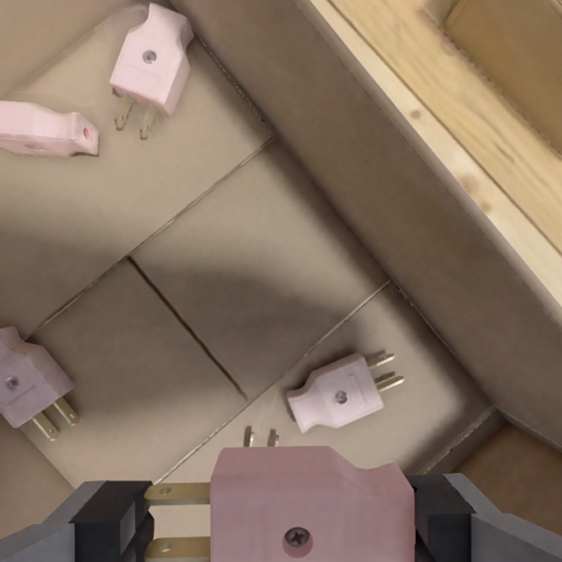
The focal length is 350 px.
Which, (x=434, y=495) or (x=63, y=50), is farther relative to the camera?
(x=63, y=50)

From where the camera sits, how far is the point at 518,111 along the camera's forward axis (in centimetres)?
19.4

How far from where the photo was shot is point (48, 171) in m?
0.180

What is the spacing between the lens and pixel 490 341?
13.4 cm

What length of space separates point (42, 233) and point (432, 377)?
214mm

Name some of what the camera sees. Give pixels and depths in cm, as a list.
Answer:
- pink plug (292, 511): 7.0 cm

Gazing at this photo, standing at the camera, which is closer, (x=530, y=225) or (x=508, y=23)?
(x=508, y=23)

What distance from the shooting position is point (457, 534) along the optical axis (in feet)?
0.211

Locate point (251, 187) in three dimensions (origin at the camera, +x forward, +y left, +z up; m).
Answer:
(0.185, 0.015, 0.049)

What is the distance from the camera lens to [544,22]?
154mm

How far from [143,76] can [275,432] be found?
18.5cm

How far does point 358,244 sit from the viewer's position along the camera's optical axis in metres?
0.186

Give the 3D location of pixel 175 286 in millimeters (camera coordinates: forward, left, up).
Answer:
(184, 55, -3)

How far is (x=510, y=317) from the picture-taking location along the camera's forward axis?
4.26 inches

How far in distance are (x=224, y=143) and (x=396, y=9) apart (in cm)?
12.0

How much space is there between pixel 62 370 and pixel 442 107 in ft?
0.806

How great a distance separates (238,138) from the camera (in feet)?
0.599

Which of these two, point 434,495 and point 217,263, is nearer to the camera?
point 434,495
